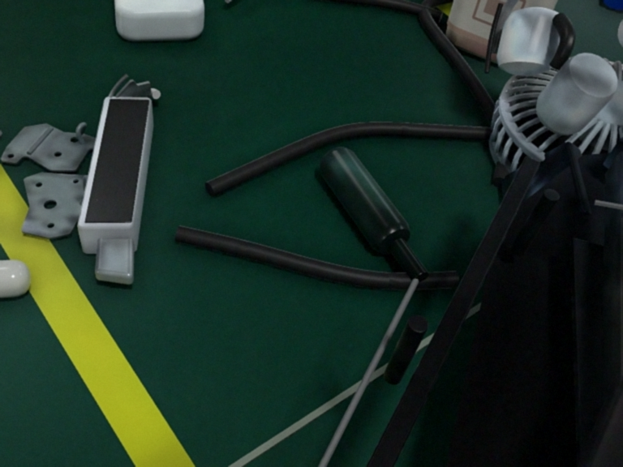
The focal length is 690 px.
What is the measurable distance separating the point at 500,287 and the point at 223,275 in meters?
0.141

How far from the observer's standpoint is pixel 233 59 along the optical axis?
48.6cm

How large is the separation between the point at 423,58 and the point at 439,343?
1.009ft

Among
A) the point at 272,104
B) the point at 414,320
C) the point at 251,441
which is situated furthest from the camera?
the point at 272,104

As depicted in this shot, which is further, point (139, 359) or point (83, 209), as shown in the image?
point (83, 209)

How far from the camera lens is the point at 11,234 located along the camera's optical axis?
1.196 feet

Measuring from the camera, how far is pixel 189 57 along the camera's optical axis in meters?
0.481

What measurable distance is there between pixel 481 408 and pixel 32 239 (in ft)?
0.795

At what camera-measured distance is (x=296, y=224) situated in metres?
0.394

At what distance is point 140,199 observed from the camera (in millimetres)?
375

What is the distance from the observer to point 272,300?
14.09 inches

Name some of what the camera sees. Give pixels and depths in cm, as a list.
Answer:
- black cables [220,239]: 36.8 cm
- metal bracket [54,139]: 40.7 cm
- long rectangular box [121,209]: 35.5 cm

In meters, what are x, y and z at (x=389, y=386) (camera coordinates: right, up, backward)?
(0.038, -0.074, -0.334)

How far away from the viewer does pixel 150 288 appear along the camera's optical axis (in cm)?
35.4

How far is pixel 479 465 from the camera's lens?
0.261m

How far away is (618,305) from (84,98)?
33.7 centimetres

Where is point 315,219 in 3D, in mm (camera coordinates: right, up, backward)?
(2, 8, -398)

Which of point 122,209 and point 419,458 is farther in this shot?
point 122,209
